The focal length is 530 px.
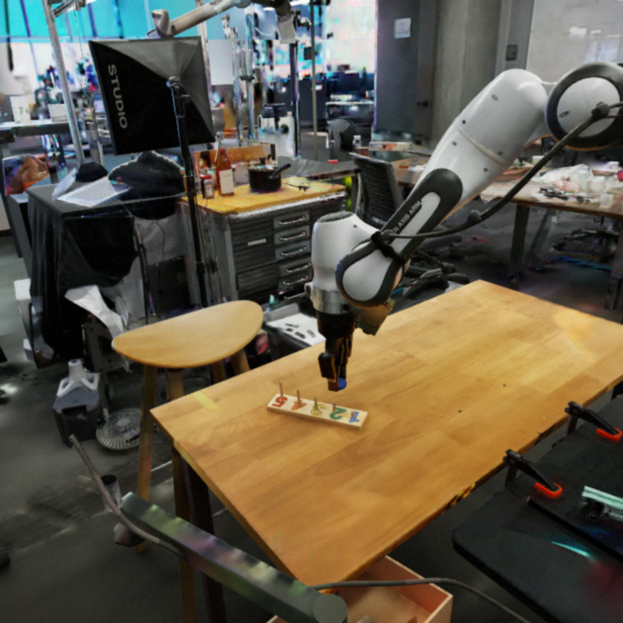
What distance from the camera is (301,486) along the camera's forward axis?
37.45 inches

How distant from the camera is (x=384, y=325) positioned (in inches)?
60.32

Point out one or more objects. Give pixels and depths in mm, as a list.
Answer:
- stool (242, 324): 1467 mm
- pot (256, 182): 2525 mm
- bottle (225, 170): 2447 mm

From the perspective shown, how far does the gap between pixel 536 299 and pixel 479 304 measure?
0.619ft

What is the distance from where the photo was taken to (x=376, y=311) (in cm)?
99.2

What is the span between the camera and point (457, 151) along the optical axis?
778 millimetres

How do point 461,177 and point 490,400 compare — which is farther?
point 490,400

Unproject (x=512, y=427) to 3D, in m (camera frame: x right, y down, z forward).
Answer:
(0.410, 0.238, 1.084)

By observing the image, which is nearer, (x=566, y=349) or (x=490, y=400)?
(x=490, y=400)

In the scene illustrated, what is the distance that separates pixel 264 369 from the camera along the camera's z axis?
4.359ft

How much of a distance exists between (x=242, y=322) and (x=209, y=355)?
17.3 cm

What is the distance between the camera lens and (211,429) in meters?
1.112

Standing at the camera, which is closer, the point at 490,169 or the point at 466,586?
the point at 466,586

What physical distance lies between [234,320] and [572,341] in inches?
36.01

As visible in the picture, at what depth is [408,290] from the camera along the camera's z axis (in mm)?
2369

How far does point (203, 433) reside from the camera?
110.0cm

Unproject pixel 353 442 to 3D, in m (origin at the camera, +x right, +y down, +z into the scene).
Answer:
(0.083, 0.261, 1.058)

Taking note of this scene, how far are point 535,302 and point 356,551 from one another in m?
1.113
